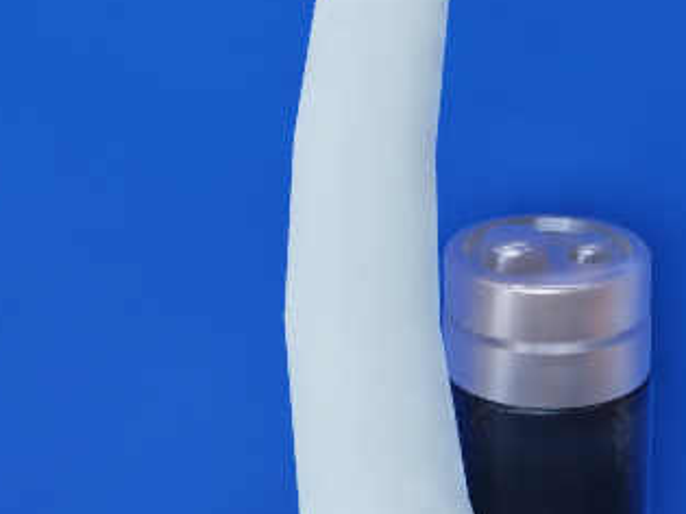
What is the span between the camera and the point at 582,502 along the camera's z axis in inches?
4.58

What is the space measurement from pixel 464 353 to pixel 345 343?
0.072 meters

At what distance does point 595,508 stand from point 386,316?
74 mm

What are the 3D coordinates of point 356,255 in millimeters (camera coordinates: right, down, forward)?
(0, 0, 46)

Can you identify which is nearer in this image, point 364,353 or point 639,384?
point 364,353

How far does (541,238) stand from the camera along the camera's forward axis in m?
0.115

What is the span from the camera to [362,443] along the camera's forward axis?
42 millimetres

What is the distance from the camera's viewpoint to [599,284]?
111 millimetres

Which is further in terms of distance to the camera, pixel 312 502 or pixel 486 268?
pixel 486 268

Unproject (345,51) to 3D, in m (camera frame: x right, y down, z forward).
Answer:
(0.000, -0.005, 0.052)

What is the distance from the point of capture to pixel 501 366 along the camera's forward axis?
114 mm

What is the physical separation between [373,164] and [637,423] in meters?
0.071

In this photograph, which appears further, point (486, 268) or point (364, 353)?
point (486, 268)

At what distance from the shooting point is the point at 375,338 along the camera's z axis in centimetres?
4.4

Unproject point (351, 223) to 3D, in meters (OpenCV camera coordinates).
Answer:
(0.000, -0.001, 0.047)

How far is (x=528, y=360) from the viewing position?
113 millimetres

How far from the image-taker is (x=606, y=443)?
0.378 ft

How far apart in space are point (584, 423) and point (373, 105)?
0.067m

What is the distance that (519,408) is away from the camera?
0.114m
